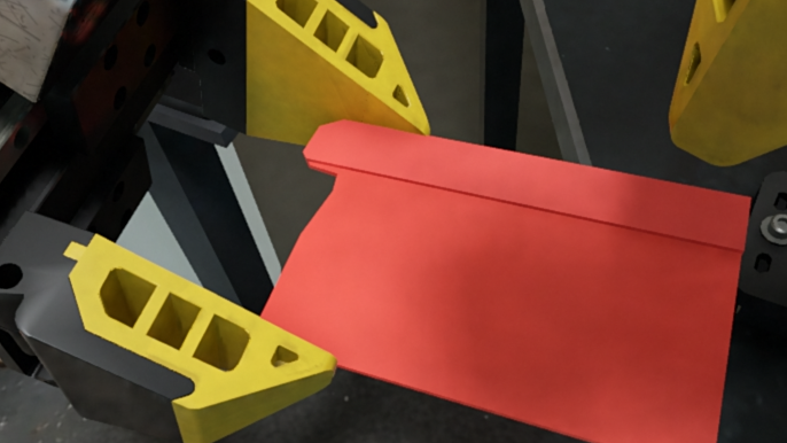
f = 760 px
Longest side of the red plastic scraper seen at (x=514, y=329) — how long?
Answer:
~108 millimetres
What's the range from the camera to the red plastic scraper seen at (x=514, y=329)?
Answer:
~179 millimetres
